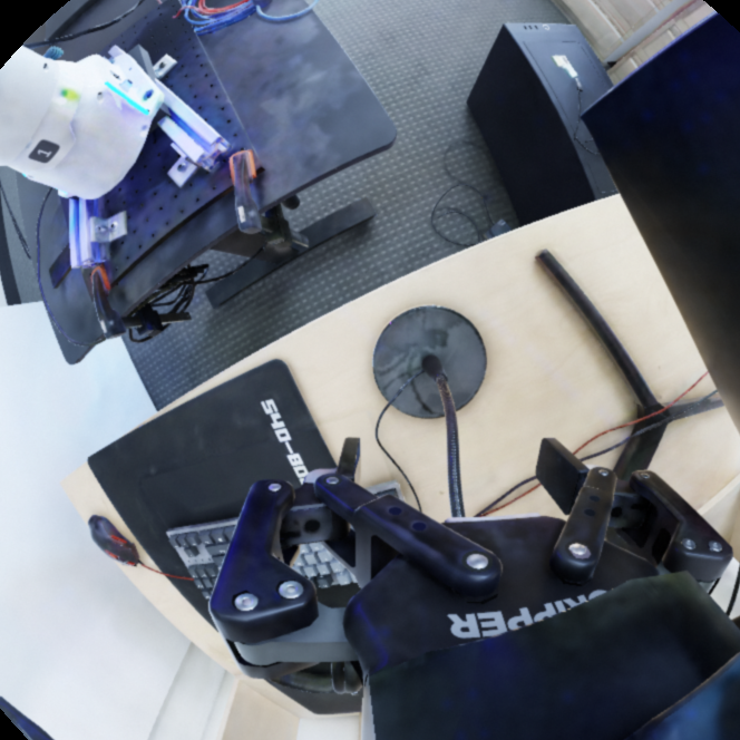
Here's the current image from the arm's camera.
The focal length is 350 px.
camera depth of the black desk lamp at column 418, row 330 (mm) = 340
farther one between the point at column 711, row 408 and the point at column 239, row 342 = point at column 239, row 342
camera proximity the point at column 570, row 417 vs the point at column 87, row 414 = point at column 570, row 417
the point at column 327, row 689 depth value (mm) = 446
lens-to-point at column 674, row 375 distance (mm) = 355
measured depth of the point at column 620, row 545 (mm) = 319
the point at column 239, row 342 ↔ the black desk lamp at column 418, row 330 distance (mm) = 956
